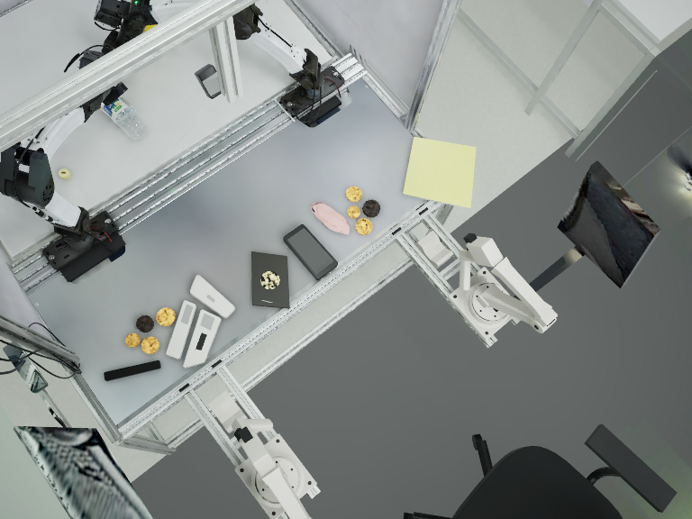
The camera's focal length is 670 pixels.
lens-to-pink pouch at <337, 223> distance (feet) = 6.2
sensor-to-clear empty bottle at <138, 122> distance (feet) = 6.2
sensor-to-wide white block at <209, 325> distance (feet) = 5.8
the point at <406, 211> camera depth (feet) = 6.3
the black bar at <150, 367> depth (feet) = 5.7
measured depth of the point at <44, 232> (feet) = 6.1
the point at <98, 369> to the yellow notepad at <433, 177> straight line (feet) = 3.5
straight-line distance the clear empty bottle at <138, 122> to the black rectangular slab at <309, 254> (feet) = 2.0
